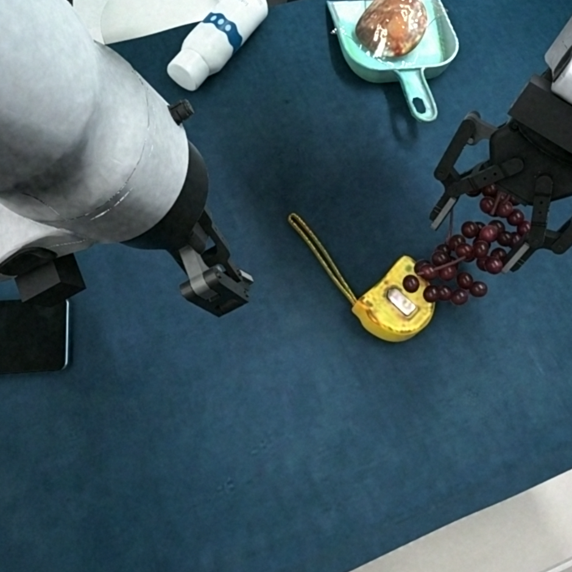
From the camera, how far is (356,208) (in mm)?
652

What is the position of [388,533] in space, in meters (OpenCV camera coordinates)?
(0.094, 0.226, 0.545)

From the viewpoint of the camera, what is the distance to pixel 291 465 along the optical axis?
55.6cm

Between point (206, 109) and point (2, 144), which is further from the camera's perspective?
point (206, 109)

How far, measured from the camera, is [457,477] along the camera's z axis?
0.568m

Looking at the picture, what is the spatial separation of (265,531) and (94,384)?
0.208m

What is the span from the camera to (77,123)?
0.735ft

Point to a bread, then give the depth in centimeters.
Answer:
[381, 34], 69.9 centimeters

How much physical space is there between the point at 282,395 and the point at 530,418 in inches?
9.79

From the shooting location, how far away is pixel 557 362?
61.7cm

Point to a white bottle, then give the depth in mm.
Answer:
[239,25], 669 mm

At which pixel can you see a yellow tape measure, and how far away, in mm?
(410, 310), 580 mm

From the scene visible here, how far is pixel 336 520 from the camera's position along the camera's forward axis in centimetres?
54.4

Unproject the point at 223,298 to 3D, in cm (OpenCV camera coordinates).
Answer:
(-4.1, 0.8, 38.8)

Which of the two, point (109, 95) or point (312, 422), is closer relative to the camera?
point (109, 95)

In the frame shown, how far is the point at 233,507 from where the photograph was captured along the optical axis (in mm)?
539

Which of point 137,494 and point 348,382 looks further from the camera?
point 348,382

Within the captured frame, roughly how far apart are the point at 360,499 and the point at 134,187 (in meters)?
0.393

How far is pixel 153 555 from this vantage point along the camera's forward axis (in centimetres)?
52.0

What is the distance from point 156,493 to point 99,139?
1.259ft
